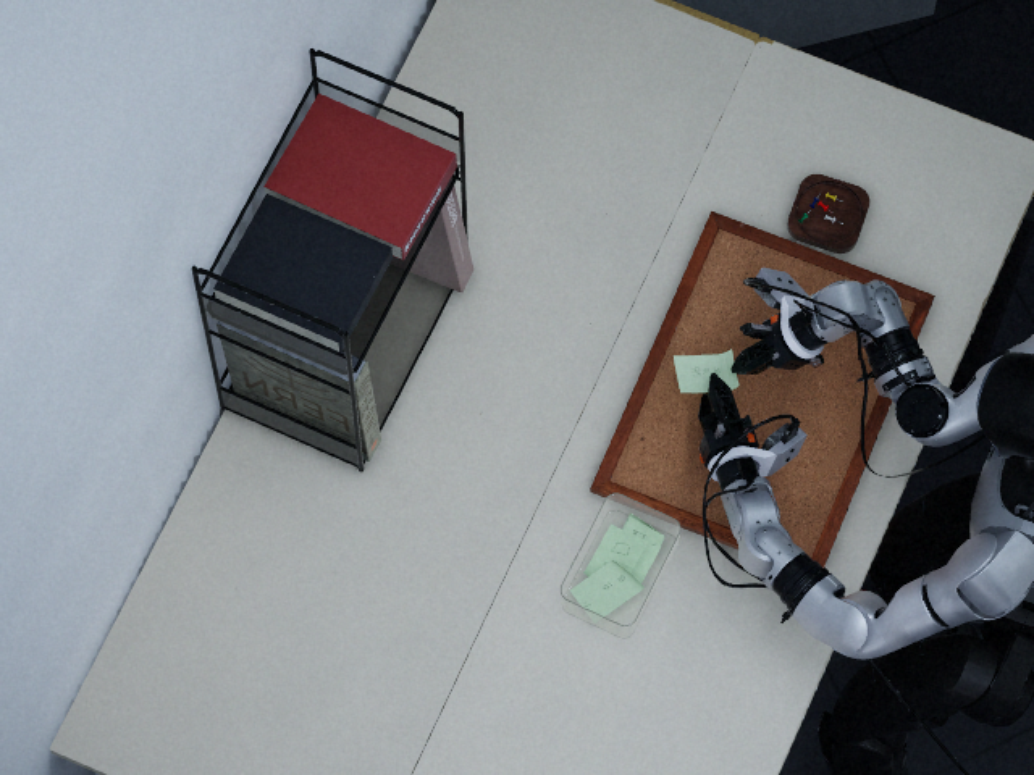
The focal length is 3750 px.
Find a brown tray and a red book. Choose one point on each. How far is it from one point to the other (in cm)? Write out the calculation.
Brown tray: pixel (813, 184), depth ~ 470.9 cm
Red book: pixel (335, 168), depth ~ 435.9 cm
Gap in the image plane ~ 58.3 cm
Depth gap = 470.9 - 435.9 = 35.0 cm
Total distance = sqrt(gap in the image plane**2 + depth gap**2) = sqrt(58.3**2 + 35.0**2) = 68.0 cm
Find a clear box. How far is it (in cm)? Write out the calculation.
Location: (624, 627)
Edge pixels: (589, 624), (648, 507)
Size in the image = sqrt((648 - 589)**2 + (624 - 507)**2) = 131 px
Real size ~ 15.9 cm
Depth = focal length * real size / size in the image = 3750 * 15.9 / 131 = 455.2 cm
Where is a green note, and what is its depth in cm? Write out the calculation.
Location: (632, 546)
Edge pixels: (598, 548), (634, 568)
Size in the image = sqrt((634 - 598)**2 + (568 - 548)**2) = 41 px
Real size ~ 5.1 cm
Depth = focal length * real size / size in the image = 3750 * 5.1 / 41 = 466.5 cm
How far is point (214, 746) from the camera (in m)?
4.461
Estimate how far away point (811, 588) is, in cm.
432.9
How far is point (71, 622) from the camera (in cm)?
433.6
